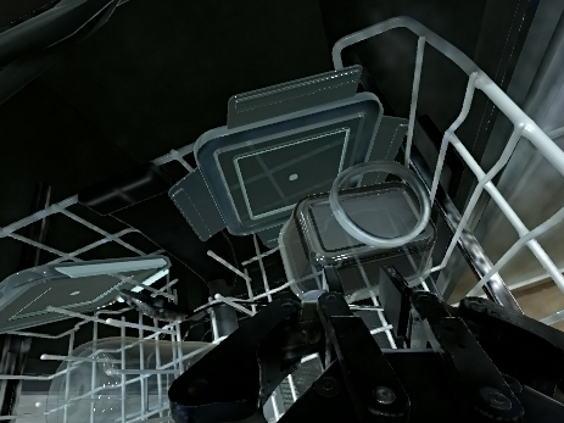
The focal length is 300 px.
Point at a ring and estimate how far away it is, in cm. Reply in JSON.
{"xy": [409, 179], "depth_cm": 28.3}
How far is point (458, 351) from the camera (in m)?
0.09
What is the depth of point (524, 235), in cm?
16.0
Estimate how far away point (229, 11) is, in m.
0.59
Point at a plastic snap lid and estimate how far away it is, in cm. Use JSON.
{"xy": [269, 179], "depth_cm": 26.7}
